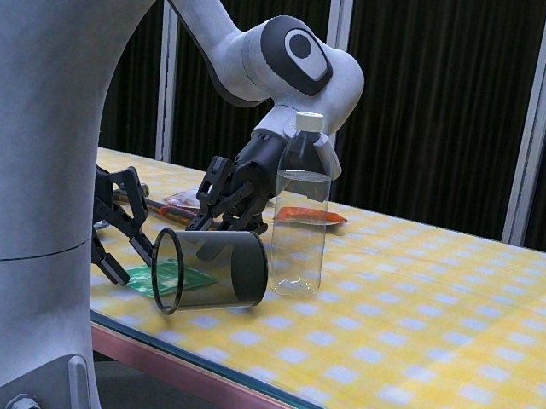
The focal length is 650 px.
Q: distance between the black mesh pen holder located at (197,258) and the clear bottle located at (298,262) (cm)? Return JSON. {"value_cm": 14}
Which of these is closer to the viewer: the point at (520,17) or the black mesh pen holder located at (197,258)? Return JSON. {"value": "black mesh pen holder located at (197,258)"}
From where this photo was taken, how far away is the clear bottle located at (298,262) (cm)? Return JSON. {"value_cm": 73}
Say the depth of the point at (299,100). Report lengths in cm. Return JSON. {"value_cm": 86}
